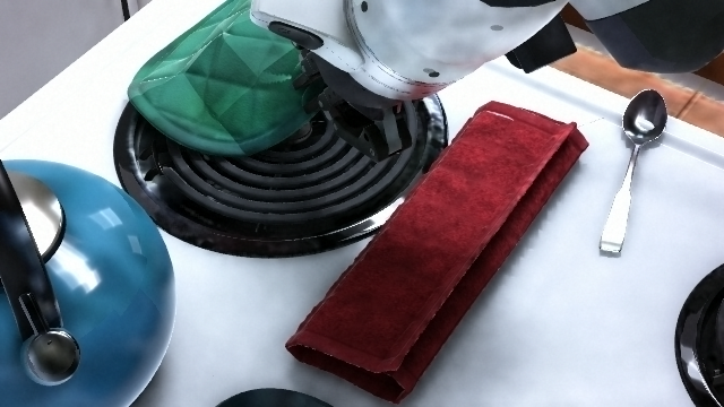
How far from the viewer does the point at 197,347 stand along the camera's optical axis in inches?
36.13

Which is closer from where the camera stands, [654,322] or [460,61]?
[460,61]

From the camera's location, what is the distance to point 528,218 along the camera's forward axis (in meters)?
0.964

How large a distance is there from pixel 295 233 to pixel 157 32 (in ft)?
0.798

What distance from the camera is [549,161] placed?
3.258ft

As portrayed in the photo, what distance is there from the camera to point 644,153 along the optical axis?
40.57 inches

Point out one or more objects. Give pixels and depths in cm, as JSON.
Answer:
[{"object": "red cloth", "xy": [367, 348], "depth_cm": 87.7}, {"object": "spoon", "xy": [641, 104], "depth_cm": 105.2}]

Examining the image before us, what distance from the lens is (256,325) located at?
3.050 feet

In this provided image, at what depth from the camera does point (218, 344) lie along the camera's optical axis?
919 millimetres

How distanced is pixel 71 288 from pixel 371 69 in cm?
21.0

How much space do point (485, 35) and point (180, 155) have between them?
0.395m

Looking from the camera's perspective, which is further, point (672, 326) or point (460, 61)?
point (672, 326)

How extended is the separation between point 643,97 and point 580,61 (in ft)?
4.825

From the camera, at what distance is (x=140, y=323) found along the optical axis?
2.724ft

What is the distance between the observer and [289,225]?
100.2 cm

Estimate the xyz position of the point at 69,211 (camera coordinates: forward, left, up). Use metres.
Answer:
(0.842, 0.172, -0.005)

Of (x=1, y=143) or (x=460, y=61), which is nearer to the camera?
(x=460, y=61)

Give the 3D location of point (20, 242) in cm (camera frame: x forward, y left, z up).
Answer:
(75.4, 17.9, -2.1)
